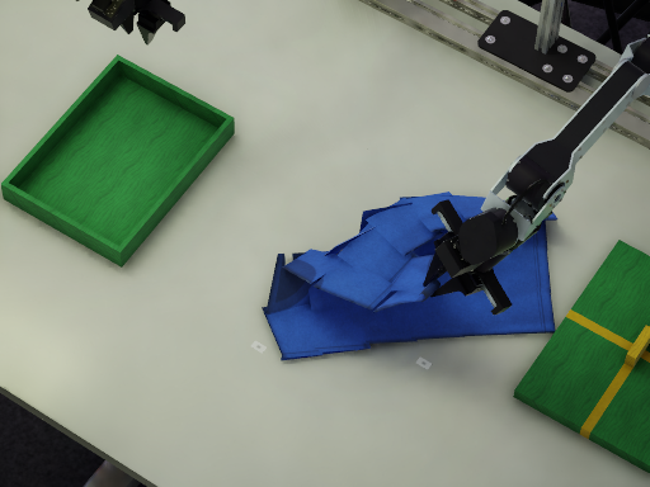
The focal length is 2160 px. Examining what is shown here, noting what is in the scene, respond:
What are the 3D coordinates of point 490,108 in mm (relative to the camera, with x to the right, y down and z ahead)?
(249, -203, 3240)

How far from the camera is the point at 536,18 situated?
333.7 cm

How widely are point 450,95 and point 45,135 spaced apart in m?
0.61

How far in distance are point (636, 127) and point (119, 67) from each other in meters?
0.78

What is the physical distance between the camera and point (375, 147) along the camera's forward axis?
125.80 inches

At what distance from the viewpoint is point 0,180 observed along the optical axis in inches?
123.96

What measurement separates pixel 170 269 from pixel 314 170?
0.882 ft

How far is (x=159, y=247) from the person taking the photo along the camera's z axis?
3.09 m

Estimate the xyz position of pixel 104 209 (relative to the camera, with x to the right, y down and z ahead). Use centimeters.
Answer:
(-31.9, -4.9, 311.9)

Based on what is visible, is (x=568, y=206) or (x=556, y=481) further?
(x=568, y=206)

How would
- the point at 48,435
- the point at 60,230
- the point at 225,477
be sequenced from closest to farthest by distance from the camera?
the point at 225,477, the point at 60,230, the point at 48,435

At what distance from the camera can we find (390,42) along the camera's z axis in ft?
10.84

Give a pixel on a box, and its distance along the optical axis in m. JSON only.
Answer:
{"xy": [123, 117], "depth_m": 3.211}

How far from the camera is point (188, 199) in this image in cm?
313.7

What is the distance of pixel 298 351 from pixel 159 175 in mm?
363

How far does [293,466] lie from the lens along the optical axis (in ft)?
9.53

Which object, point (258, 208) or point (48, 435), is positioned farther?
point (48, 435)

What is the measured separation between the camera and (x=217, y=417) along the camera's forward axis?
2.94 meters
